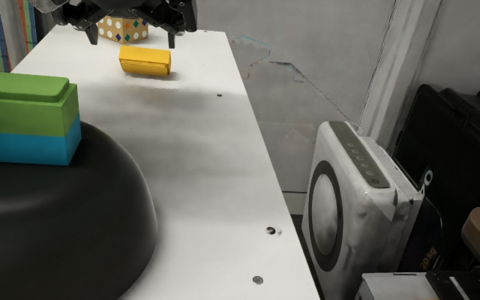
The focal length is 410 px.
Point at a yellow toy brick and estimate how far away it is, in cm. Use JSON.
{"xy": [131, 55], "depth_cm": 53.0}
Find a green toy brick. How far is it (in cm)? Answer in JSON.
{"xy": [25, 96], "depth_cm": 21.7}
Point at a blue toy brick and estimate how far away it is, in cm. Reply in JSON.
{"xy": [31, 154], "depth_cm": 23.2}
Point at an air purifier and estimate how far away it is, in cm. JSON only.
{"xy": [379, 222], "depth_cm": 105.2}
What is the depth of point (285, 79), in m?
1.445
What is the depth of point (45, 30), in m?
1.166
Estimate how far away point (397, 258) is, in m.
1.217
